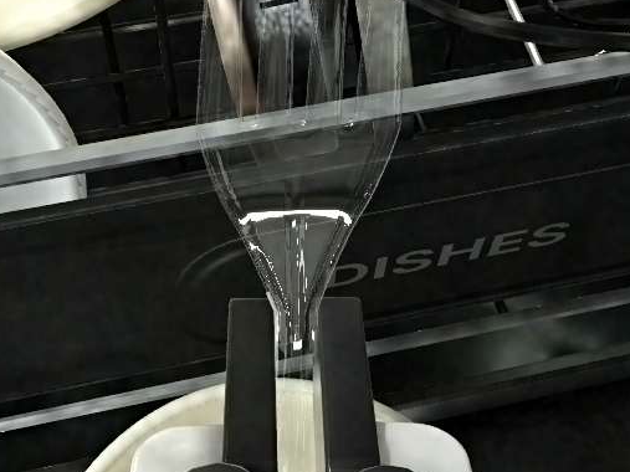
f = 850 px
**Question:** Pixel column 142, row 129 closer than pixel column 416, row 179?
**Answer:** No.

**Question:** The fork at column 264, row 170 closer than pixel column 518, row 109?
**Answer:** Yes.

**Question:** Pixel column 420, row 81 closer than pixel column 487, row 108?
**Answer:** Yes.

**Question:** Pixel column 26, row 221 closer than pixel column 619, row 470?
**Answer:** Yes.

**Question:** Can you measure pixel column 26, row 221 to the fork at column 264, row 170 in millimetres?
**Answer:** 54 millimeters.

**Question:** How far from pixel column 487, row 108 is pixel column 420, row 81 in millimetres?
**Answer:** 79 millimeters.

